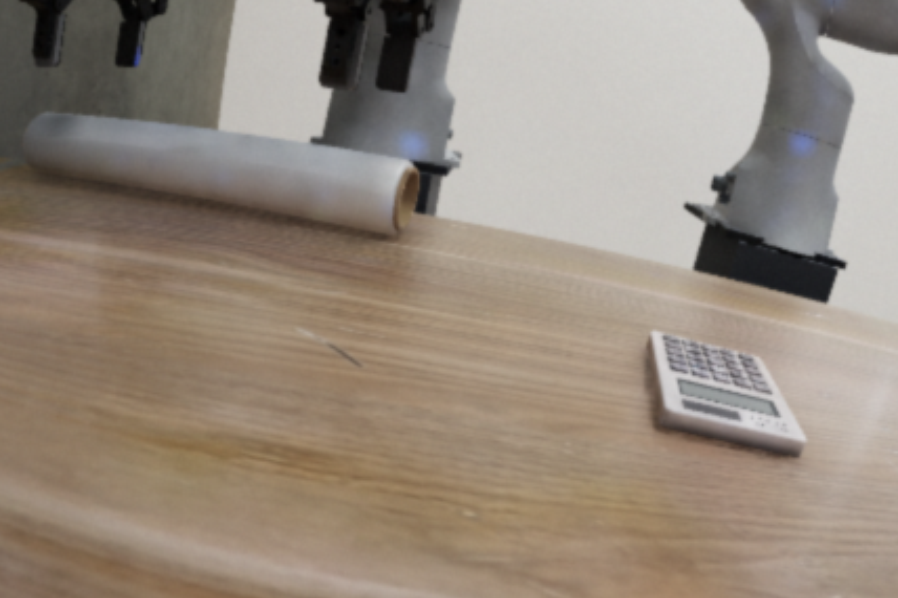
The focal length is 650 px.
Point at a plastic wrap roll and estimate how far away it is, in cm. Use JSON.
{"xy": [305, 179], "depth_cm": 36.3}
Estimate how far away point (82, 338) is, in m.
0.19
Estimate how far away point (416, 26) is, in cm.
38.6
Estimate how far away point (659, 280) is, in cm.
43.7
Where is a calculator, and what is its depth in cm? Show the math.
Pixel: (680, 372)
Opposite edges: (652, 377), (790, 412)
Size in pixels = sqrt((790 - 652)**2 + (412 - 377)**2) = 142 px
Actual size ~ 5.7 cm
Distance from the camera = focal length * actual size / size in pixels = 650 * 5.7 / 142 = 26.1 cm
